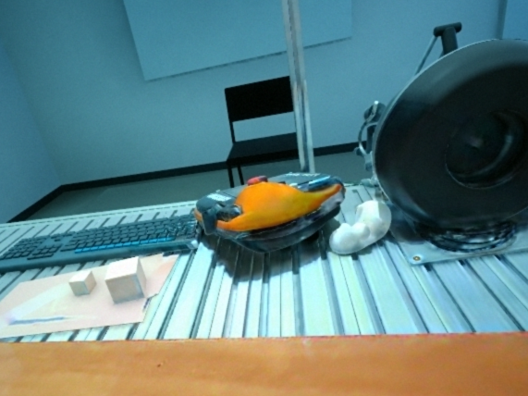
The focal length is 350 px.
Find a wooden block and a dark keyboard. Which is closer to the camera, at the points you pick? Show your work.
Wooden block: at (132, 275), depth ≈ 51.9 cm
Dark keyboard: at (176, 229), depth ≈ 69.0 cm
Compare the depths: 51.9 < 69.0
Closer to the camera: wooden block
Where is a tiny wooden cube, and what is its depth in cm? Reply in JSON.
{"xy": [84, 284], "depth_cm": 56.7}
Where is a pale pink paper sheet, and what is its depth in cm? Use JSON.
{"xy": [21, 303], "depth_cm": 59.3}
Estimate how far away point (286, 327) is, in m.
0.429
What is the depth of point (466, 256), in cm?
47.0
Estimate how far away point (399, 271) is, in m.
0.478
